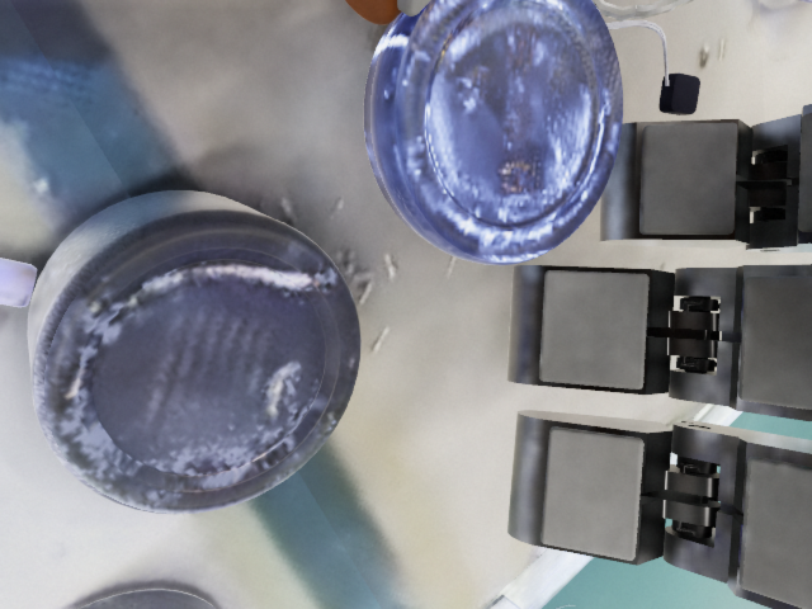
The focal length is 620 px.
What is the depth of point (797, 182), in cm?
14.6
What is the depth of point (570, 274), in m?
0.142
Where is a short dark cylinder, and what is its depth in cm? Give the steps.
Position in the image: (242, 368)
Edge pixels: (30, 364), (361, 336)
Span in the image = √((361 - 30)² + (364 - 336)²) = 332 px
True span ≈ 6.2 cm
Distance = focal length × true span / span in the image = 620 × 6.2 / 332 = 11.6 cm
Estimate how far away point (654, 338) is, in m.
0.141
